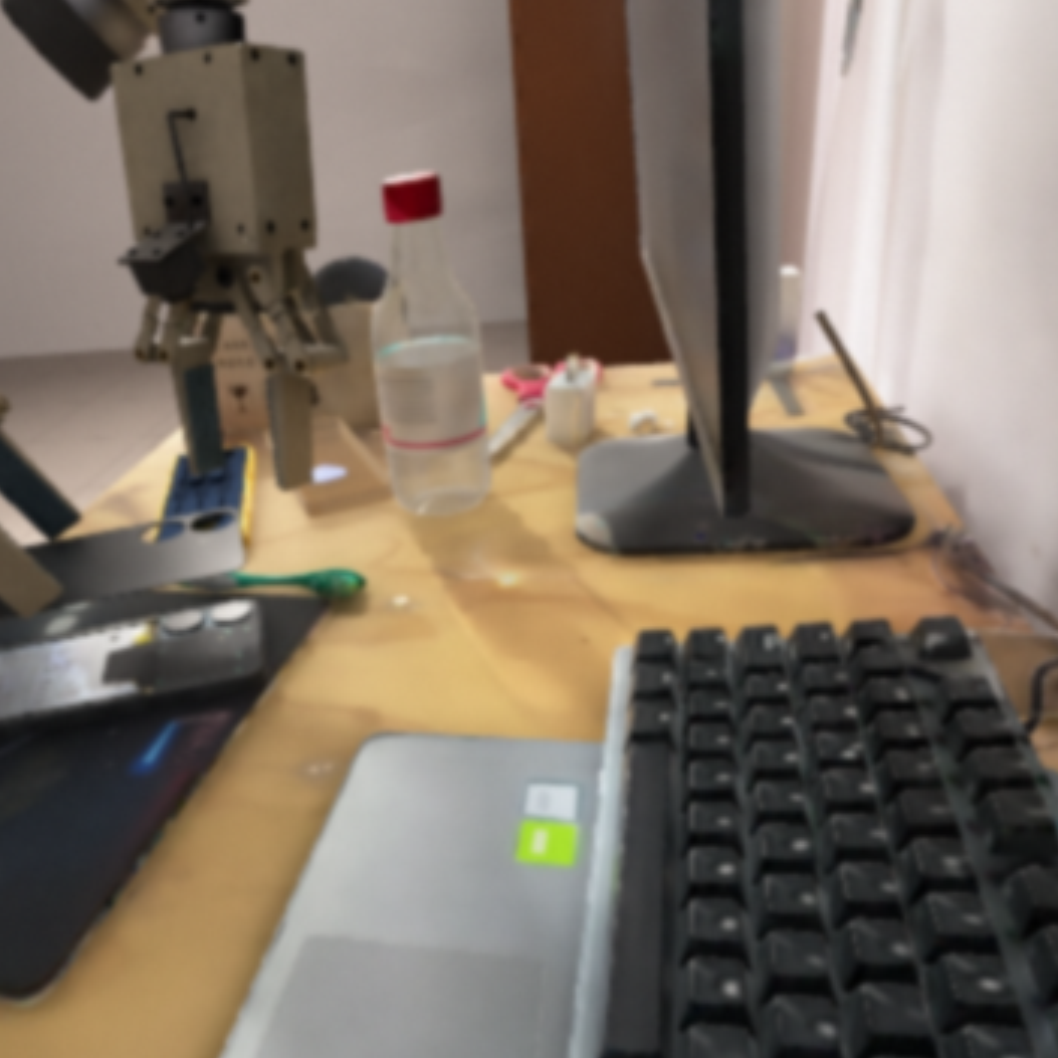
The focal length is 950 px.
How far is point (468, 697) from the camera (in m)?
0.428
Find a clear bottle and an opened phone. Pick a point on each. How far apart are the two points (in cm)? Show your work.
Clear bottle: pixel (411, 381), depth ≈ 55.3 cm
Opened phone: pixel (13, 688), depth ≈ 46.1 cm
Difference across the image ≈ 25.7 cm
Depth difference = 55.3 − 46.1 = 9.2 cm
Total distance = √(difference across the image² + depth difference²) = √(25.7² + 9.2²) = 27.3 cm
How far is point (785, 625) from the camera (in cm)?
44.8
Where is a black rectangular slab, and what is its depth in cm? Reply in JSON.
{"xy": [116, 550], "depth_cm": 45.9}
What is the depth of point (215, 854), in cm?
36.0
